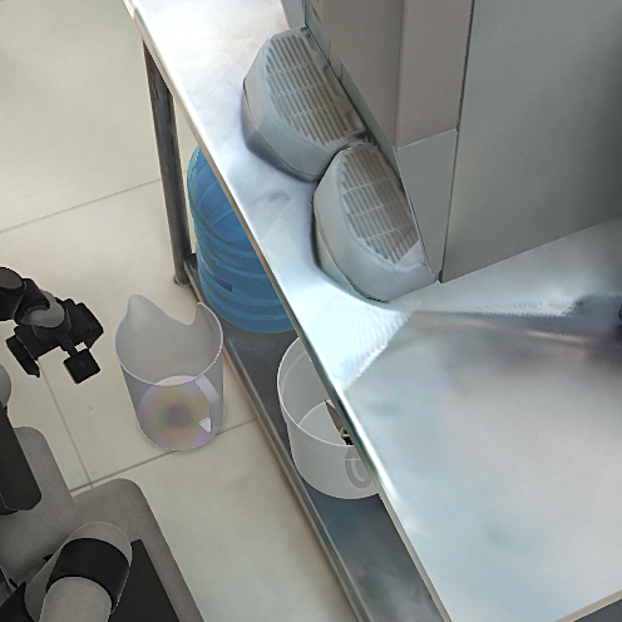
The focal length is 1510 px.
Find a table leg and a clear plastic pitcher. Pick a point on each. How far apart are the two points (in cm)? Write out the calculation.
Table leg: pixel (178, 225), depth ≈ 281.9 cm
Clear plastic pitcher: pixel (149, 349), depth ≈ 276.7 cm
Offset in the image plane ≈ 23.5 cm
Depth offset = 281.9 − 276.7 = 5.2 cm
Distance = √(offset in the image plane² + depth offset²) = √(23.5² + 5.2²) = 24.1 cm
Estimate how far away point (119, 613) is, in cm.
242.0
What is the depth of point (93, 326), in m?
2.381
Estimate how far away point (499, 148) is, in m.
1.890
